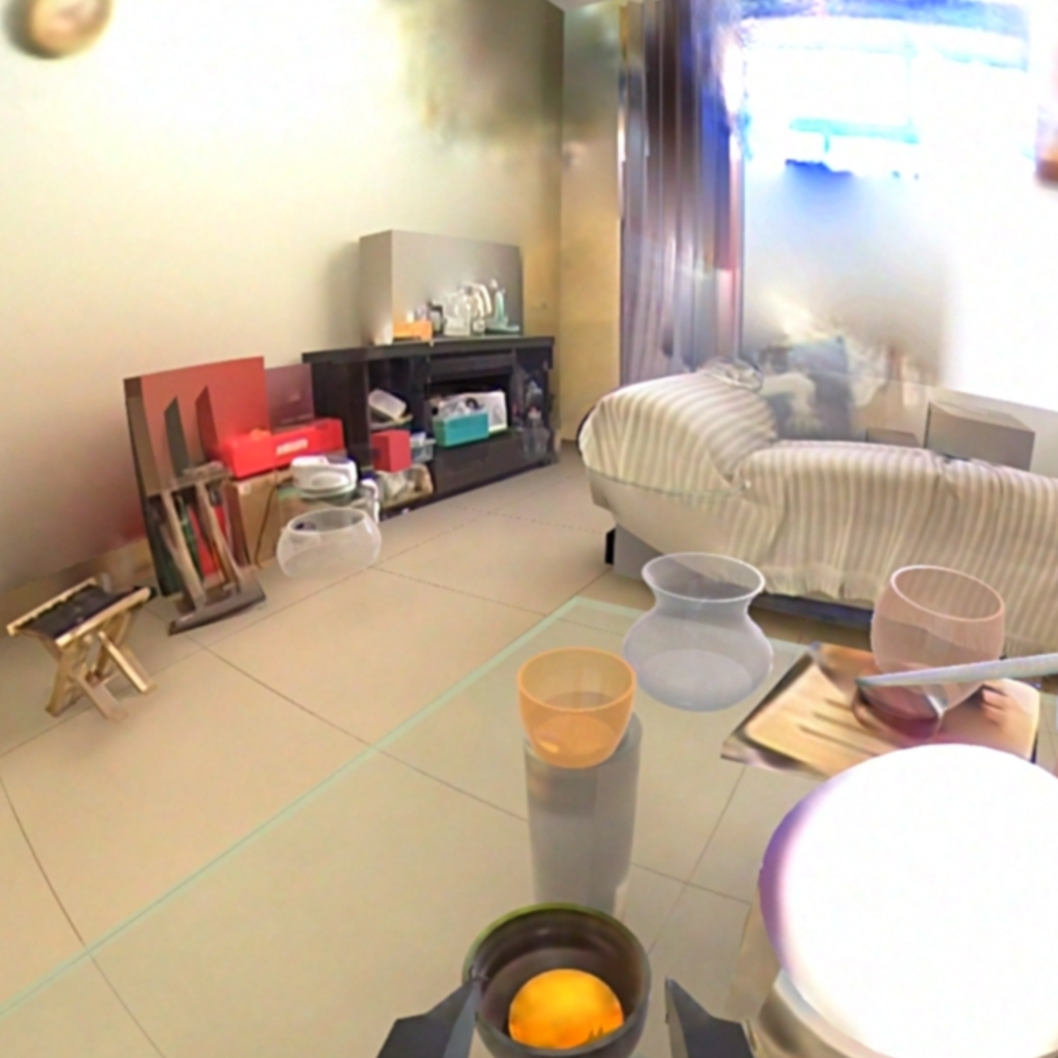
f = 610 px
The actual distance between the clear glass container at (x=708, y=609) and the amber cup at (x=586, y=729) is close to 10.6 cm.
The width of the amber cup at (x=586, y=729) is 6.4 cm.
Edge to edge, the clear glass container at (x=708, y=609) spans 9.3 cm.
